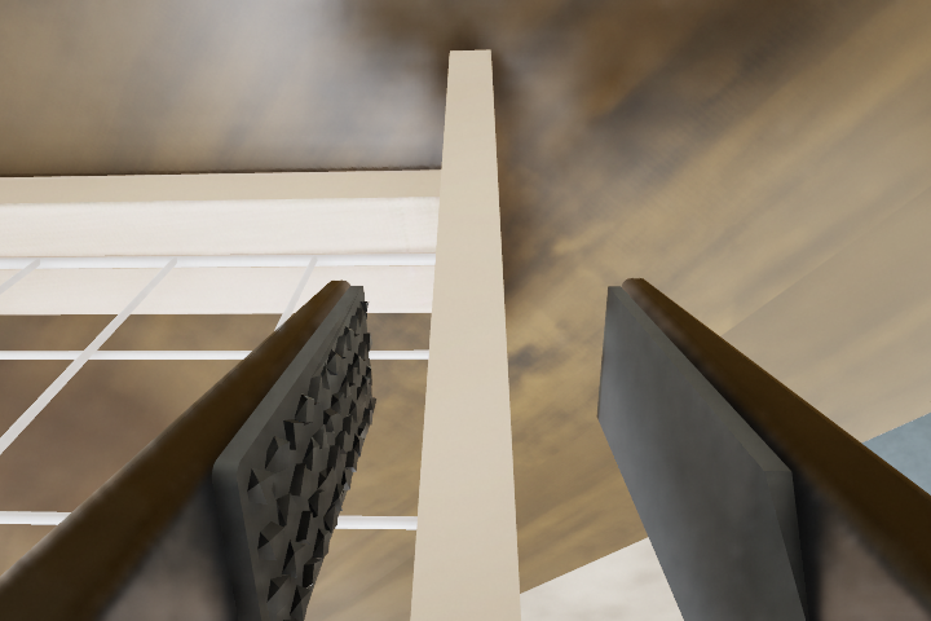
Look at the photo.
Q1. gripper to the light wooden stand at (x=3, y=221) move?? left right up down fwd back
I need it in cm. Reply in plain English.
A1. Move the gripper 16.3 cm to the left, 0.6 cm up and 9.0 cm forward.

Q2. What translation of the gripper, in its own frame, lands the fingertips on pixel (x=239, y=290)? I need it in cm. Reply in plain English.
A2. Measured from the fingertips in the gripper frame, pixel (x=239, y=290) lies 8.7 cm to the left, 2.0 cm down and 9.7 cm forward.

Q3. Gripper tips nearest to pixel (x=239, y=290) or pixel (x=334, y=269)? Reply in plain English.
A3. Pixel (x=334, y=269) — that one's closer.

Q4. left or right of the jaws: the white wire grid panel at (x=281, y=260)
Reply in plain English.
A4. It's left for the white wire grid panel at (x=281, y=260).

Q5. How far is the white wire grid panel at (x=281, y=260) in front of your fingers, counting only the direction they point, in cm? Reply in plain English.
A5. The white wire grid panel at (x=281, y=260) is 9.2 cm ahead.

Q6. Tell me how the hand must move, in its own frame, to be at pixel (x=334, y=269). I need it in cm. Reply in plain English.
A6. Using the gripper's own axes, the move from the fingertips to pixel (x=334, y=269) is 5.1 cm to the left, 1.1 cm down and 9.5 cm forward.

